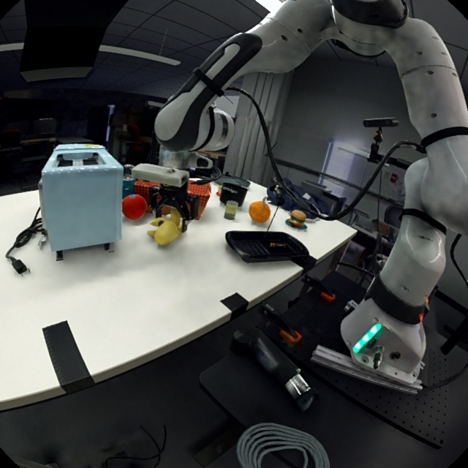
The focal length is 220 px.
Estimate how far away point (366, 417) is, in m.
0.24
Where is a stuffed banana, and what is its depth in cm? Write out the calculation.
Position in the image: (171, 224)
Opposite edges: (152, 238), (179, 218)
Apparent span = √((179 − 152)² + (238 − 218)²) = 34 px
Physical span ≈ 9.2 cm
Depth = focal length × physical span ÷ apparent span = 220 × 9.2 ÷ 34 = 59.5 cm
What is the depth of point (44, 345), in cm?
21.0
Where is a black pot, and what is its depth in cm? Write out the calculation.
Position in the image: (227, 188)
Opposite edges: (220, 192), (244, 198)
Apparent span = √((244 − 220)² + (198 − 192)²) = 25 px
Physical span ≈ 10.5 cm
Depth = focal length × physical span ÷ apparent span = 220 × 10.5 ÷ 25 = 92.4 cm
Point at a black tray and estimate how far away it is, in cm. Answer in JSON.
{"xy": [251, 244], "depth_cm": 65.7}
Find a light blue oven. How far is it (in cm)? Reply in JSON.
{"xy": [70, 200], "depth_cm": 35.2}
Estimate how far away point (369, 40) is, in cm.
20.5
